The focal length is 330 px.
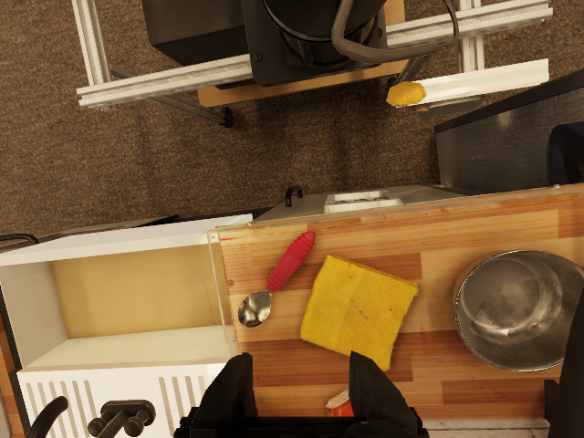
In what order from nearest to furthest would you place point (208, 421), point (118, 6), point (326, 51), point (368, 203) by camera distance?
point (208, 421) → point (326, 51) → point (368, 203) → point (118, 6)

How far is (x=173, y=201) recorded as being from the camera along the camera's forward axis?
0.948 m

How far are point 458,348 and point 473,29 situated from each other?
32.2 centimetres

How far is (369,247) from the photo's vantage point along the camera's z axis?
0.359 m

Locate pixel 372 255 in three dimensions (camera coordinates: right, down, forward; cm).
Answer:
(8.7, 3.9, 35.9)

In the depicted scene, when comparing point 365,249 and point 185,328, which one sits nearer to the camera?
point 365,249

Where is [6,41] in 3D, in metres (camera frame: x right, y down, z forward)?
(-0.811, -0.505, 0.945)

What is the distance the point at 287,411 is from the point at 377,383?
305mm

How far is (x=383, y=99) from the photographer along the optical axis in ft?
2.710

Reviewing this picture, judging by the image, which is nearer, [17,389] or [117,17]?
[17,389]

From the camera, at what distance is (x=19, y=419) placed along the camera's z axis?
46.6 centimetres

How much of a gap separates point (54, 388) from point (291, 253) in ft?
1.260

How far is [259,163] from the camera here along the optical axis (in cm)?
89.6

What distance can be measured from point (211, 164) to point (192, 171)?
57mm

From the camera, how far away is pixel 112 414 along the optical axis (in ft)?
1.411

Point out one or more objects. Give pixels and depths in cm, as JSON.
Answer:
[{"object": "spoon", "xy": [257, 302], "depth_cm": 38.5}, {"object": "yellow cloth", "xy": [358, 290], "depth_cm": 35.3}]

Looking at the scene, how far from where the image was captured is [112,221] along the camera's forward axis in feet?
3.232

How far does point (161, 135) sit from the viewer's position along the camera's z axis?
36.32 inches
